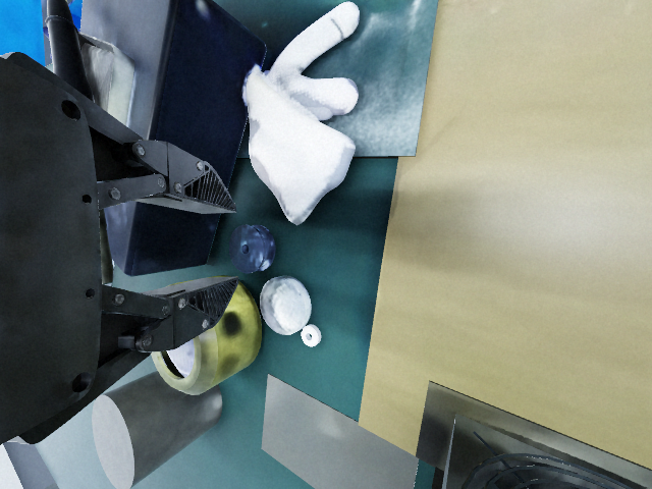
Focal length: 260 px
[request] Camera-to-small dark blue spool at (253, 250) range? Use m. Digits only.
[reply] 0.214
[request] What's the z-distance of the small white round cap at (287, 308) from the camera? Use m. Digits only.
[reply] 0.205
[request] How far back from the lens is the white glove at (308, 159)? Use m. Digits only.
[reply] 0.173
